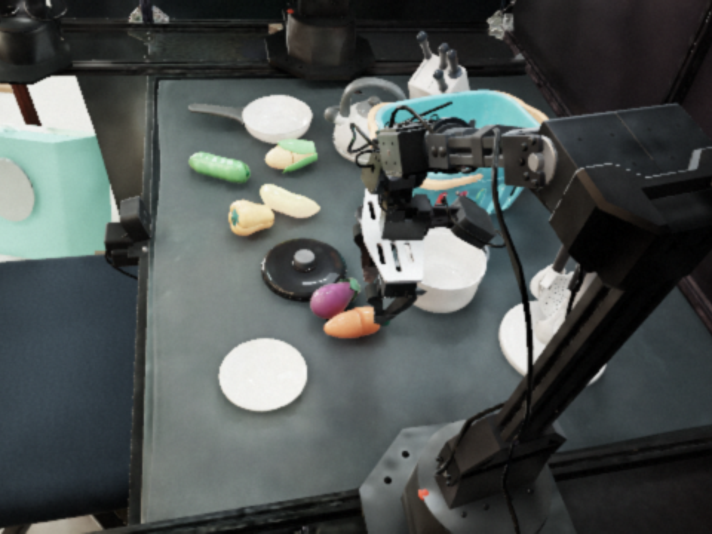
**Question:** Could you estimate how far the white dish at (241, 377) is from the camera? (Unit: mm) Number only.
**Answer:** 757

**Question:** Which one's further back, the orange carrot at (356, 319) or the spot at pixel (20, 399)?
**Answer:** spot at pixel (20, 399)

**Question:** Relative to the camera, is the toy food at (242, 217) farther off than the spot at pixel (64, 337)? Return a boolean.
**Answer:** false

